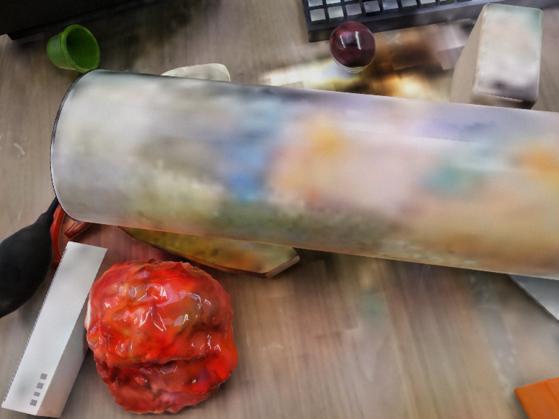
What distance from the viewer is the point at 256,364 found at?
0.400m

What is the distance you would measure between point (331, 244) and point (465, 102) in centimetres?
17.2

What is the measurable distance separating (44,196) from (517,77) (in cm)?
45.5

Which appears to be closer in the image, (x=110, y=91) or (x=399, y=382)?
(x=110, y=91)

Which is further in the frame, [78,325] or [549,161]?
[78,325]

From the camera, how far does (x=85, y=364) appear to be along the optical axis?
1.379ft

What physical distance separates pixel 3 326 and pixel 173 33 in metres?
0.367

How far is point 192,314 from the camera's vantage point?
1.195 ft

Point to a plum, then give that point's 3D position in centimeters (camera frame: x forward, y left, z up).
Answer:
(353,57), at (48.3, -7.3, 15.2)

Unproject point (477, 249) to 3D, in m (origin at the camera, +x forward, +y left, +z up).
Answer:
(0.325, -0.133, -0.027)

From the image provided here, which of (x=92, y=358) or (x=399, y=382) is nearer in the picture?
(x=399, y=382)

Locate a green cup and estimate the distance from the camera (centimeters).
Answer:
(78, 50), 57.8 centimeters

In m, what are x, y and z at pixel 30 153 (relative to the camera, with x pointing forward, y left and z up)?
(0.531, 0.272, 0.062)

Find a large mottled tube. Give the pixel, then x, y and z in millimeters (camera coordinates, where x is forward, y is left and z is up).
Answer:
(332,182), at (316, -34, 18)

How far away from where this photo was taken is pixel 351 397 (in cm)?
37.9

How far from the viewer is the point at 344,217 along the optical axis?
1.061ft

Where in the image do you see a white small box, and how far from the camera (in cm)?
(52,375), 38.8 cm

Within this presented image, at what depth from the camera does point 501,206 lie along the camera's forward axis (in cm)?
30.7

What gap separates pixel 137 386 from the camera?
376 mm

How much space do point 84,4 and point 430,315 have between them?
518 mm

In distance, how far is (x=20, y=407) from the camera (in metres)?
0.380
